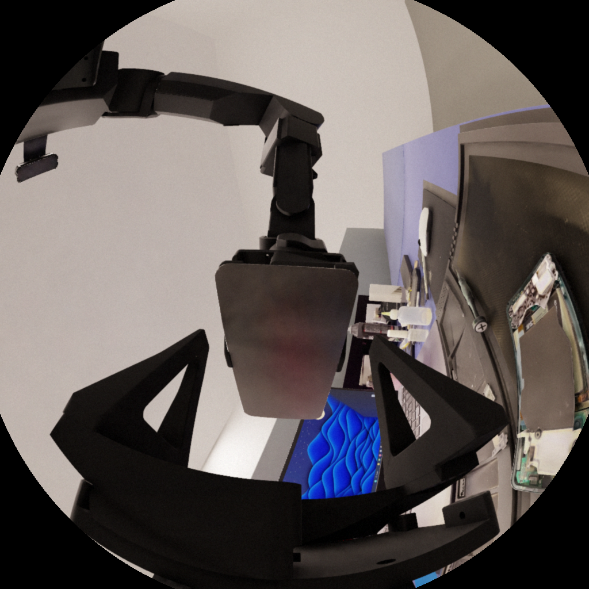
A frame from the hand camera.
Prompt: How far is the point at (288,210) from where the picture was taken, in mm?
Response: Looking through the camera, the point at (288,210) is about 255mm away.

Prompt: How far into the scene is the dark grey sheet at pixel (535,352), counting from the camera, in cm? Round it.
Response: From where the picture was taken, the dark grey sheet at pixel (535,352) is about 7cm away.

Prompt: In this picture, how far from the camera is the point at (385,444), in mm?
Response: The point at (385,444) lies at roughly 80mm from the camera.

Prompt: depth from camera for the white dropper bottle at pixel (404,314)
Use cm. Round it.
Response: The distance between the lens and the white dropper bottle at pixel (404,314) is 39cm.

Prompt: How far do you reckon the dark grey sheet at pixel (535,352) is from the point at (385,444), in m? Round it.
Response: Measured point to point, the dark grey sheet at pixel (535,352) and the point at (385,444) are 0.12m apart.

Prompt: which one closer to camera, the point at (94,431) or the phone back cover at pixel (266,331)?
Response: Between the point at (94,431) and the phone back cover at pixel (266,331), the one that comes first in depth is the point at (94,431).

